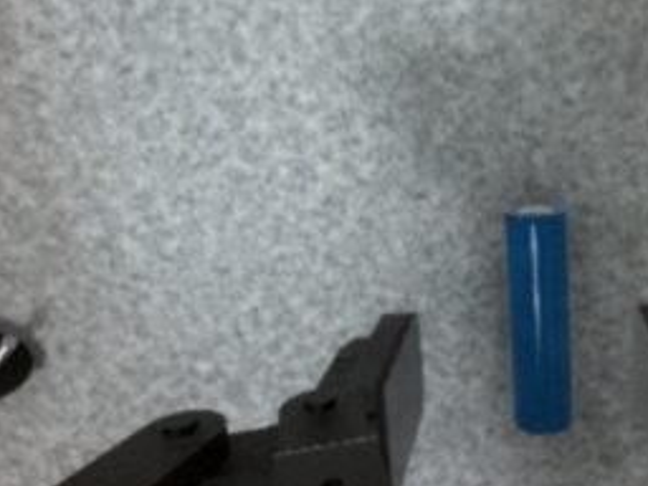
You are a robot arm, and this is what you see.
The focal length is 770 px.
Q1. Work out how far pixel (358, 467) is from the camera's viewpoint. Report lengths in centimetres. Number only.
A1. 8.9

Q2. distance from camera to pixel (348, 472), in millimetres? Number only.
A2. 89

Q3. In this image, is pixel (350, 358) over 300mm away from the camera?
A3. No

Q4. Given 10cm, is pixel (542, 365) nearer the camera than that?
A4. No

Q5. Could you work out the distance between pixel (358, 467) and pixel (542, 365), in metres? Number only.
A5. 0.131

